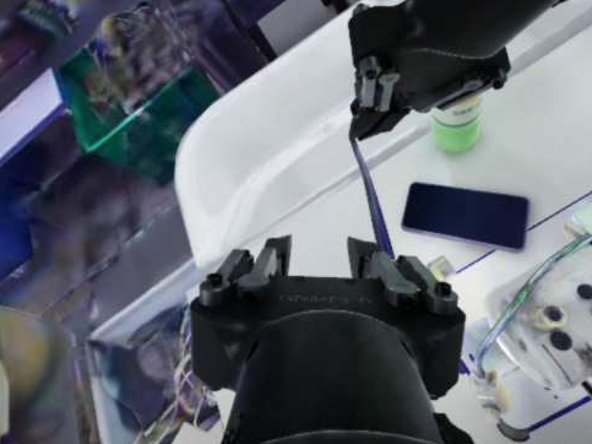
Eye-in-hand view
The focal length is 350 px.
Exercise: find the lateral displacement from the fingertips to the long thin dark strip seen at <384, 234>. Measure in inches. Centering the tool tip on the long thin dark strip seen at <384, 234> calls for a sideways translation of 1.8in to the right.
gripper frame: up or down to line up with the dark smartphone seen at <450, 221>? In the gripper frame, the vertical direction toward the dark smartphone seen at <450, 221> is down.
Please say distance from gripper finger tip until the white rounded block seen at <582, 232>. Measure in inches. The gap from the gripper tips to the white rounded block seen at <582, 232> is around 8.0in.
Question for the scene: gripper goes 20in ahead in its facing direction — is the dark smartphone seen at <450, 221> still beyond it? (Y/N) N
